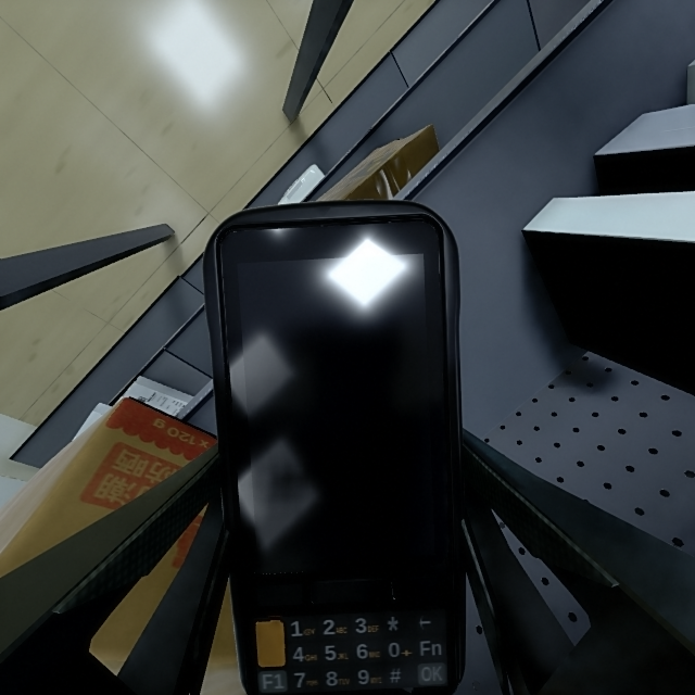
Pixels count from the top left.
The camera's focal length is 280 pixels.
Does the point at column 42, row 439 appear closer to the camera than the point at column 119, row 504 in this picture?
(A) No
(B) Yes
A

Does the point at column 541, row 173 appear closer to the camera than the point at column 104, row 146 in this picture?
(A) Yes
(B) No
A

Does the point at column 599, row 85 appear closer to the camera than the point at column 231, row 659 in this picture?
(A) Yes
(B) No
B

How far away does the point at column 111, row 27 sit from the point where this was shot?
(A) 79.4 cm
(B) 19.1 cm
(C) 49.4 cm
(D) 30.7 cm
A

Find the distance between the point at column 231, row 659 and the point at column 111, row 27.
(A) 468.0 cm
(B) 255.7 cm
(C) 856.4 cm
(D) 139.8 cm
D

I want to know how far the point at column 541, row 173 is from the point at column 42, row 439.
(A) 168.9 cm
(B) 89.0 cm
A

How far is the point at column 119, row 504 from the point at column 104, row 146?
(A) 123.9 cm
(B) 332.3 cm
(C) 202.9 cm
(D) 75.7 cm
A

